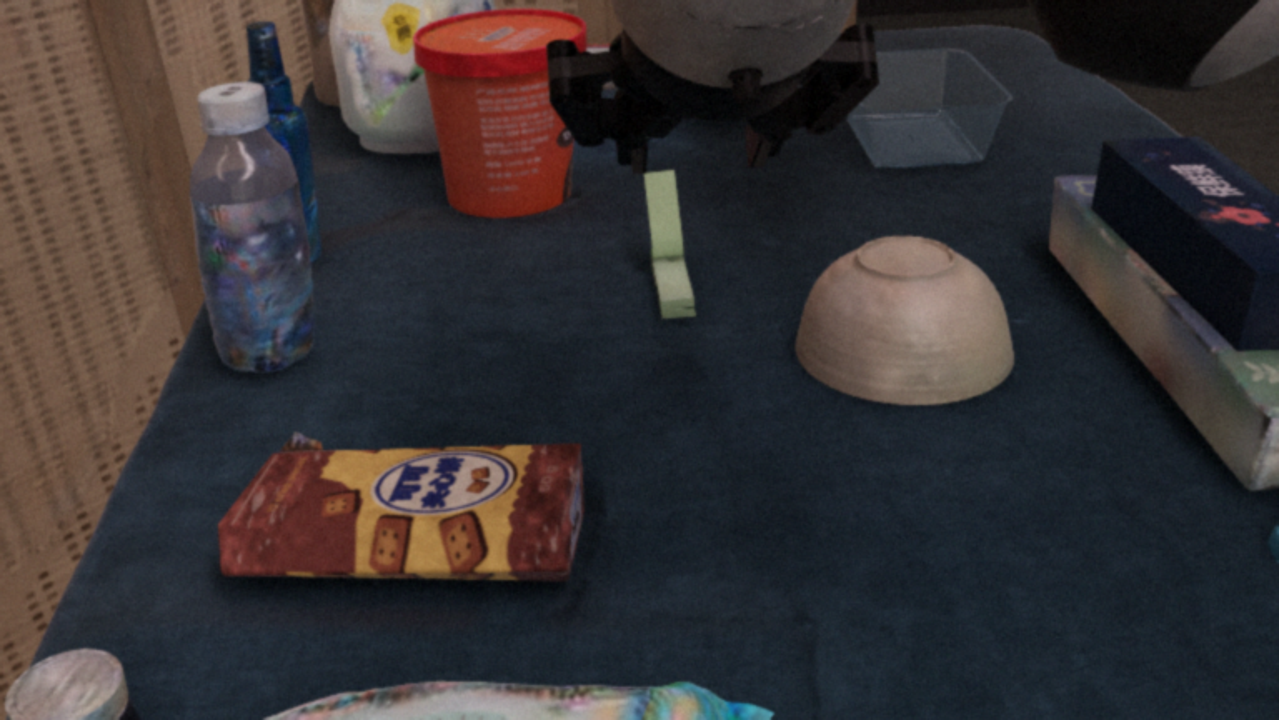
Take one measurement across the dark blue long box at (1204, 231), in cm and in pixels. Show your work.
Real size: about 6.9 cm
Endpoints: (1160, 276), (1255, 179)
Size in the image = sqrt((1255 - 1160)^2 + (276 - 179)^2) = 136 px
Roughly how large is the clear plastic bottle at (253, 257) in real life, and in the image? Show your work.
Real size: about 12.9 cm
Endpoints: (236, 135), (270, 371)
Size in the image = sqrt((270 - 236)^2 + (371 - 135)^2) = 238 px
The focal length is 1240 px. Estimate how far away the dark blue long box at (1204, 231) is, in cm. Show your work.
Depth = focal length * real size / size in the image = 1240 * 6.9 / 136 = 62.9 cm
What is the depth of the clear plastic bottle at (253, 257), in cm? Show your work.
Depth = focal length * real size / size in the image = 1240 * 12.9 / 238 = 67.2 cm
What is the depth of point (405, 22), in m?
0.905
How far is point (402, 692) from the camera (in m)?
0.388
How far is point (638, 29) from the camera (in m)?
0.415
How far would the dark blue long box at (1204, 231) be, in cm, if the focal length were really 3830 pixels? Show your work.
Depth = focal length * real size / size in the image = 3830 * 6.9 / 136 = 194.3 cm
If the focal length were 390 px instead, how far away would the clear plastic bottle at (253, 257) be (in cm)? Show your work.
Depth = focal length * real size / size in the image = 390 * 12.9 / 238 = 21.1 cm
